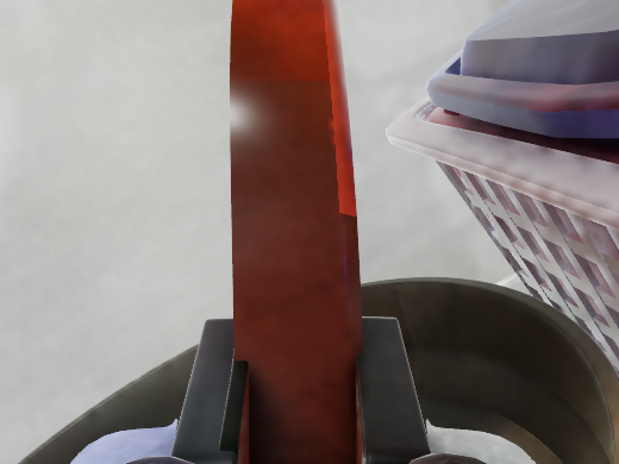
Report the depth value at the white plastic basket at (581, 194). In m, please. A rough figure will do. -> Roughly 0.13m from the viewpoint.
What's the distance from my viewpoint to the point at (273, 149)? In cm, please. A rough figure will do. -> 10cm.
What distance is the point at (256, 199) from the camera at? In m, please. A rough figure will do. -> Looks like 0.10m.
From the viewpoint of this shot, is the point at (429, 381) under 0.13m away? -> No
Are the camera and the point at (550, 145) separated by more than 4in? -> Yes
